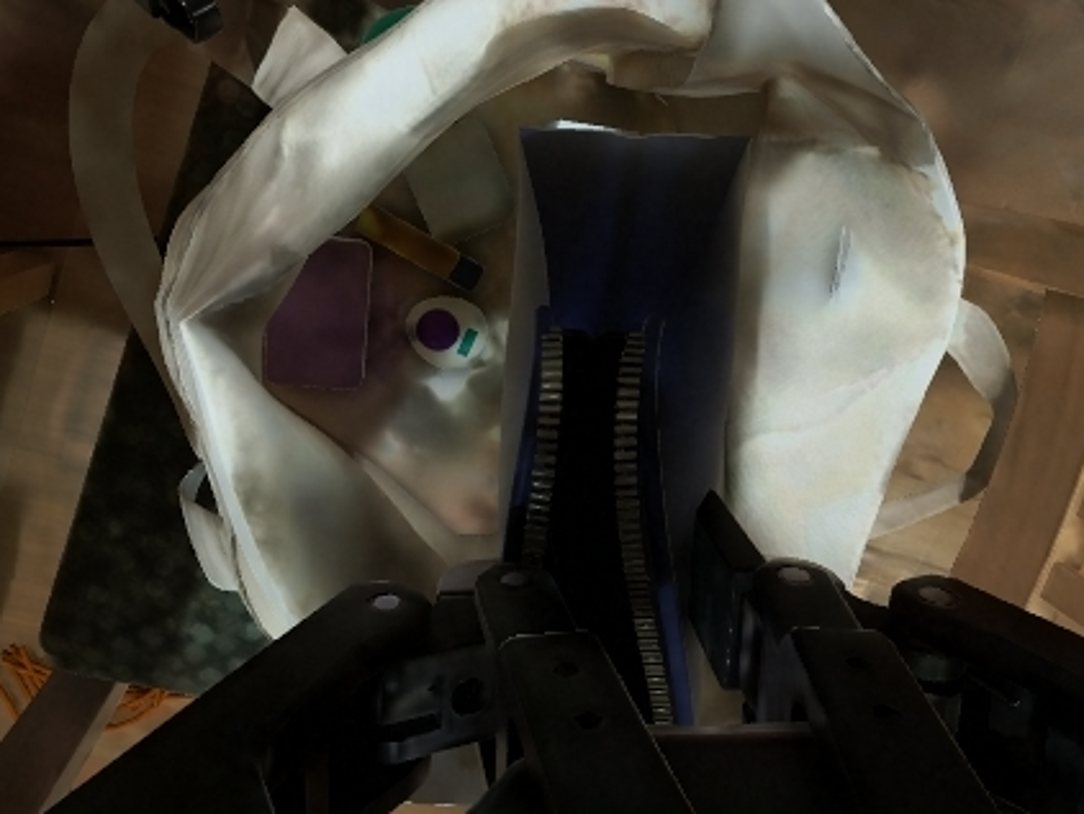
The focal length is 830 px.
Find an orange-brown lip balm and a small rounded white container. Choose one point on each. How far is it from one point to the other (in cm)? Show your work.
Orange-brown lip balm: at (386, 232), depth ≈ 41.7 cm
Small rounded white container: at (437, 322), depth ≈ 42.7 cm
Difference in the image plane ≈ 5.1 cm
Depth difference = 42.7 - 41.7 = 1.0 cm
Distance = √(difference in the image plane² + depth difference²) = √(5.1² + 1.0²) = 5.2 cm
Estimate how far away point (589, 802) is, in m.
0.07
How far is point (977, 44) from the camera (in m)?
0.90
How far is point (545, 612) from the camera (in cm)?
11.1
